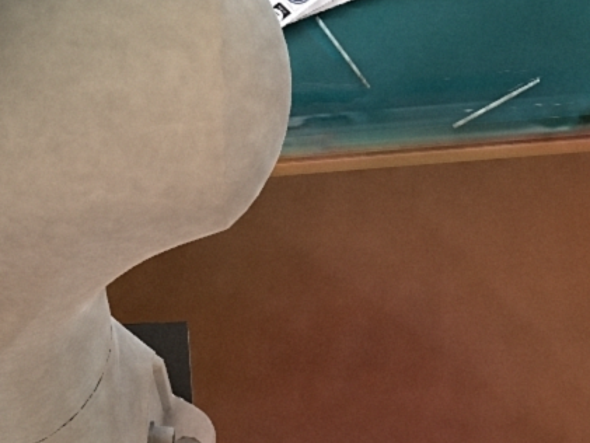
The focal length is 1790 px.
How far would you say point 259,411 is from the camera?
1.669m

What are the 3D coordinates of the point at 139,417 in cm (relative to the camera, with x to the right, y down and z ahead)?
(-6.9, 8.7, 79.0)

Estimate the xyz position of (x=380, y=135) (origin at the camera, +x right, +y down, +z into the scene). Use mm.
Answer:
(46, -46, 970)

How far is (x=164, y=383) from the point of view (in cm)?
82.8

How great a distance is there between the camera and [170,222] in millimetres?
555

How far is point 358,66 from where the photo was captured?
98.9 cm

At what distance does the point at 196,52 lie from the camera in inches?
20.95

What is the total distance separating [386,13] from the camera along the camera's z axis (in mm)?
1005

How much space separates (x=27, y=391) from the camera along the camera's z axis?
0.679 m

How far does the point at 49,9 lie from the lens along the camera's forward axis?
0.528 metres

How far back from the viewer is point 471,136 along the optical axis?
96.9 cm
